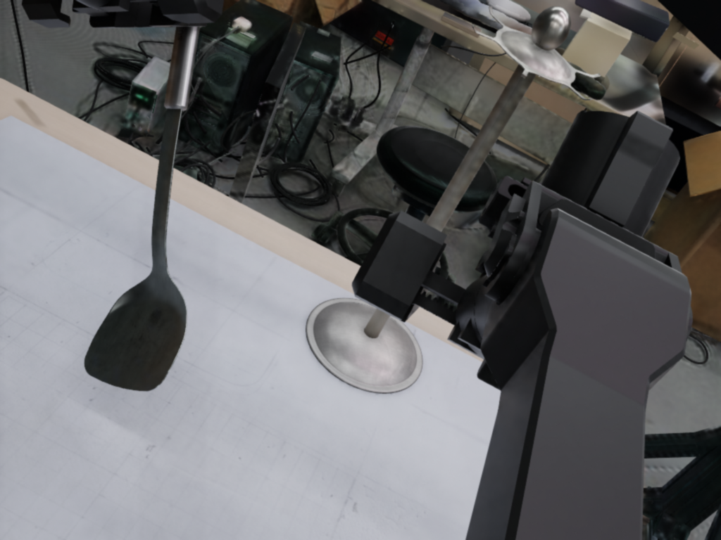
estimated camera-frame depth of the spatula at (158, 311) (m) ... 0.638
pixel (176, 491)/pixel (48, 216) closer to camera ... pixel (176, 491)
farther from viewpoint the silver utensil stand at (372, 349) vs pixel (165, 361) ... silver utensil stand at (372, 349)
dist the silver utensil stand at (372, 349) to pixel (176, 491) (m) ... 0.288
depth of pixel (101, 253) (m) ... 0.826
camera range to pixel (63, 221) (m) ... 0.841
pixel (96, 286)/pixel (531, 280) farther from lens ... pixel (96, 286)
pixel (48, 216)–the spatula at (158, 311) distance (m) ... 0.287
